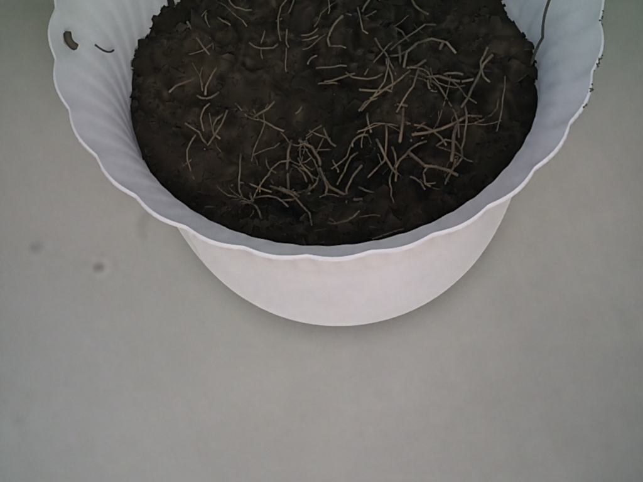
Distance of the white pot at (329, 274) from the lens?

56.2 cm

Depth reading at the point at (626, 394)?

60.0 cm

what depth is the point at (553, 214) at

62.4 cm

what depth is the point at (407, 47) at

58.9 cm

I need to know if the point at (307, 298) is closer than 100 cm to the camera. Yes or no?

yes

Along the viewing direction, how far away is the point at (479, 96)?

57.8 cm

